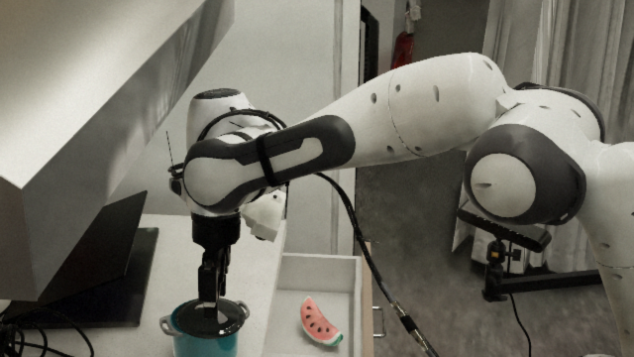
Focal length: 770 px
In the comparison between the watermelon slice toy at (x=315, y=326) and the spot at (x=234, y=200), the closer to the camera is the spot at (x=234, y=200).
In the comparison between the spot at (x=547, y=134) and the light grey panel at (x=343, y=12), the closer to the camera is the spot at (x=547, y=134).
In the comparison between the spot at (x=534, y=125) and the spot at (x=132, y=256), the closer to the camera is the spot at (x=534, y=125).
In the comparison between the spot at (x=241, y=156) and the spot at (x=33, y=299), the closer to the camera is the spot at (x=33, y=299).
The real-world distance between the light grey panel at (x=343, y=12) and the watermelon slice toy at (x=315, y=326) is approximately 669 millimetres.
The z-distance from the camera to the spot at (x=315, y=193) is 1834 millimetres.
